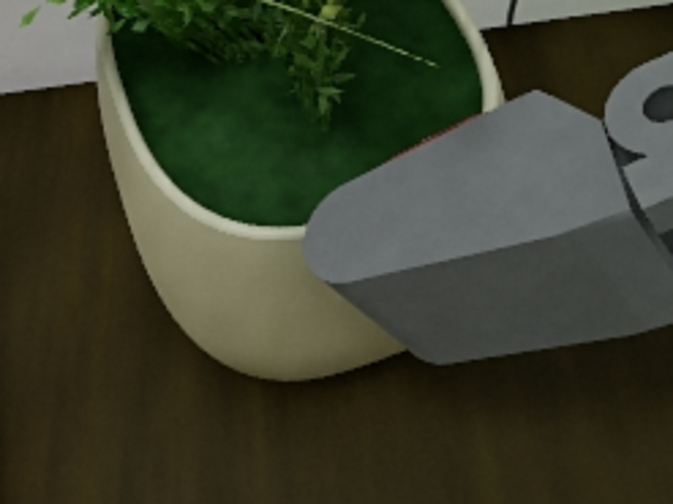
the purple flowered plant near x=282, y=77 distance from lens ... 19.6cm
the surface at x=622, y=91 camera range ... 13.2cm
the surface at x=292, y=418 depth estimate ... 22.2cm
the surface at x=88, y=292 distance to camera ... 24.4cm
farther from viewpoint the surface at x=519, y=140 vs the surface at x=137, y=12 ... the surface at x=137, y=12
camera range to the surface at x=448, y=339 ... 16.0cm
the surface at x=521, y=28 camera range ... 28.8cm
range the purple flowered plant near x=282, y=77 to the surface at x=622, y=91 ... 8.3cm
